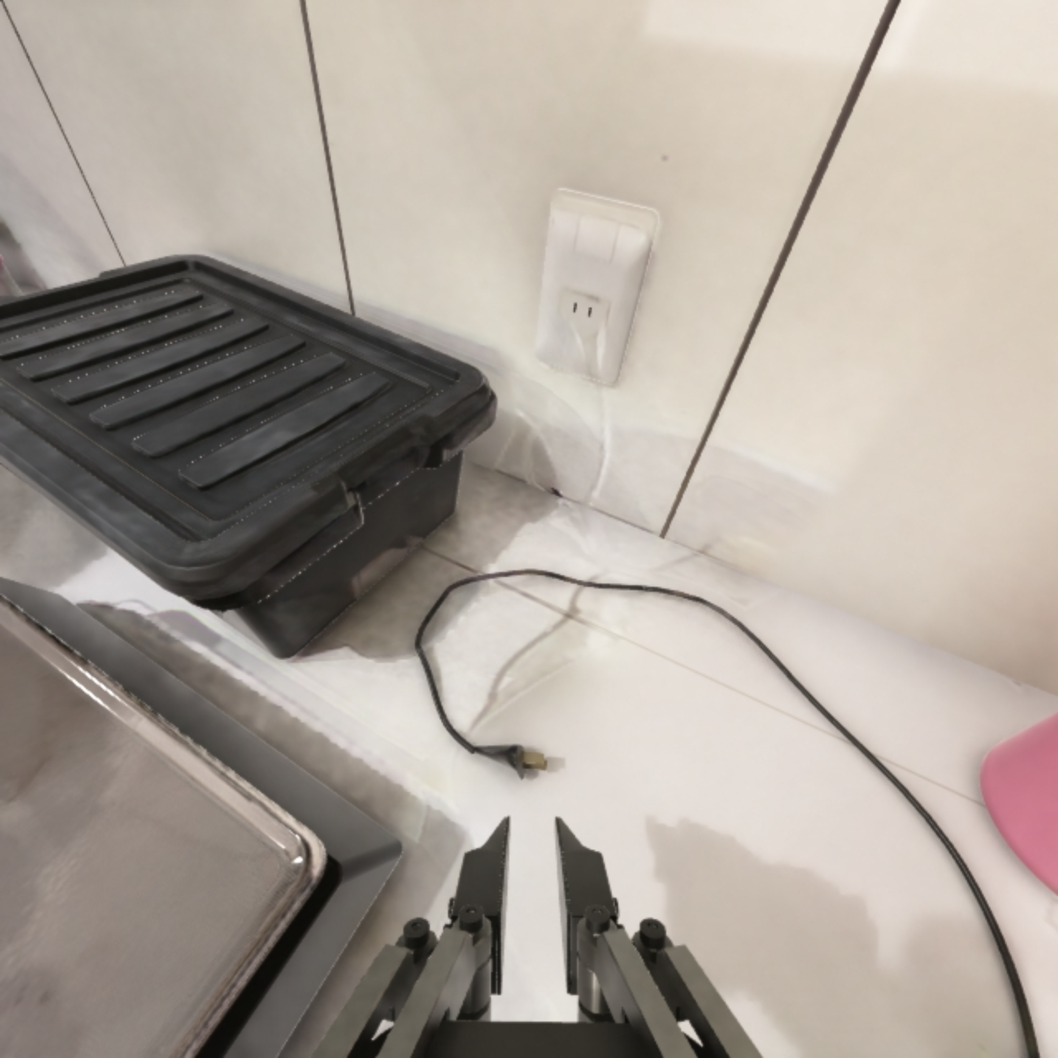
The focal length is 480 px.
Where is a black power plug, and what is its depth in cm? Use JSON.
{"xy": [513, 761], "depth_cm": 30.7}
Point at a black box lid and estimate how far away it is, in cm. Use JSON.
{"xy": [266, 438], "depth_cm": 32.8}
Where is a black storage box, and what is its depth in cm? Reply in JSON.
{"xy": [402, 516], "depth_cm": 40.7}
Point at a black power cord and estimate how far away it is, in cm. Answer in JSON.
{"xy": [981, 900], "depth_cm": 30.2}
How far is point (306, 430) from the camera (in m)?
0.34
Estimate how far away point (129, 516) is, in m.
0.26
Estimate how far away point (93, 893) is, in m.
0.19
